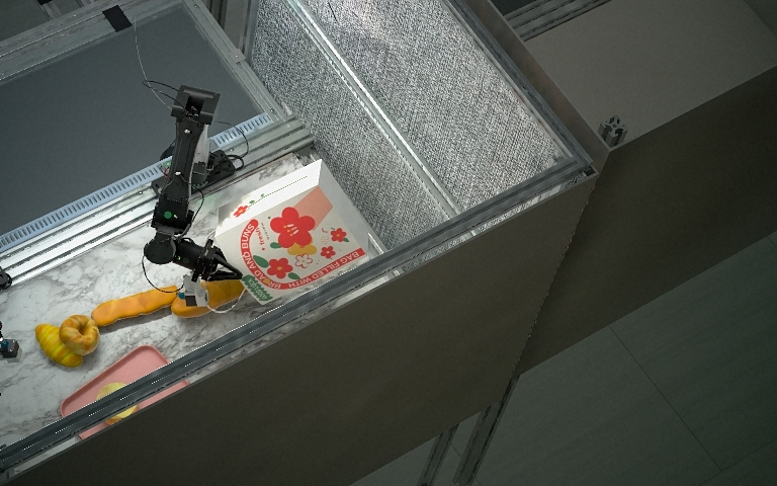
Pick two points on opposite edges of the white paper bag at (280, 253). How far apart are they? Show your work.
Real span ≈ 23.6 cm
Opposite edges: (252, 192), (297, 288)
Span in the image = √((297 - 252)² + (288 - 192)²) = 106 px
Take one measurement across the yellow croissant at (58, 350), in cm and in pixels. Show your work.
Real span ≈ 12.6 cm
Opposite edges: (38, 325), (73, 367)
Span in the image = √((73 - 38)² + (367 - 325)²) = 55 px
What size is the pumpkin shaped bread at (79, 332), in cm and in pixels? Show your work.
Real span ≈ 9.1 cm
Opposite edges: (65, 319), (95, 348)
Span in the image = √((95 - 65)² + (348 - 319)²) = 42 px
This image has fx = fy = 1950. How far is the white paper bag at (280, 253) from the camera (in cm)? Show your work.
Depth = focal length × real span / span in the image = 1950 × 23.6 / 106 = 434.2 cm
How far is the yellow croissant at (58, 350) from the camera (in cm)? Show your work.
Depth = focal length × real span / span in the image = 1950 × 12.6 / 55 = 446.7 cm
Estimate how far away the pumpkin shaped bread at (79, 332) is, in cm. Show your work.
Depth = focal length × real span / span in the image = 1950 × 9.1 / 42 = 422.5 cm
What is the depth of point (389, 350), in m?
3.81
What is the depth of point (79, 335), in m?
4.31
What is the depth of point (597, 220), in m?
4.02
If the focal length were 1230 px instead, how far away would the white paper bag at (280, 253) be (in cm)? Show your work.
Depth = focal length × real span / span in the image = 1230 × 23.6 / 106 = 273.8 cm
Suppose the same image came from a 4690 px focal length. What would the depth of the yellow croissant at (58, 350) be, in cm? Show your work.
Depth = focal length × real span / span in the image = 4690 × 12.6 / 55 = 1074.4 cm
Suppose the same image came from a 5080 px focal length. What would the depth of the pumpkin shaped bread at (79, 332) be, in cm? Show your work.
Depth = focal length × real span / span in the image = 5080 × 9.1 / 42 = 1100.7 cm
